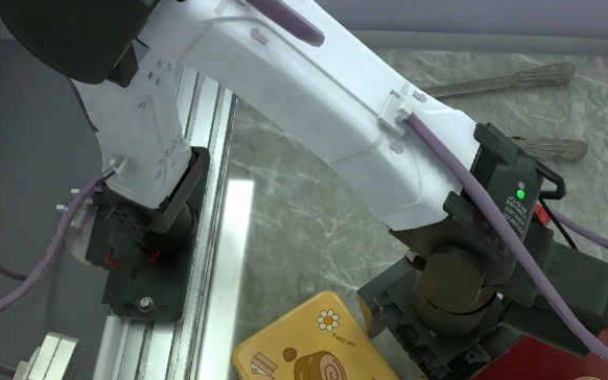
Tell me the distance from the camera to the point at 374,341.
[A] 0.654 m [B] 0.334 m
[A]
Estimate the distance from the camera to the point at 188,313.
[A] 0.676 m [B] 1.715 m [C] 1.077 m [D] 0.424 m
[A]
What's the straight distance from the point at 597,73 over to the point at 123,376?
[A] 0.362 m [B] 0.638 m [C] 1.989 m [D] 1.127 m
[B]
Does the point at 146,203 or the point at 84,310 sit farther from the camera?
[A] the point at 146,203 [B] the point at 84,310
[B]
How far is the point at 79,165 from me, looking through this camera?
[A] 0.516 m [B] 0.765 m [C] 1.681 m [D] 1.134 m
[B]
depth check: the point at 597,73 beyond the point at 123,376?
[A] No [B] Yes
[B]
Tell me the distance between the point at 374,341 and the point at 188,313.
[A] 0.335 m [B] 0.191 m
[B]
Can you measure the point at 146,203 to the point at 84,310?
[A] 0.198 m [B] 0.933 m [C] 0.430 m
[A]
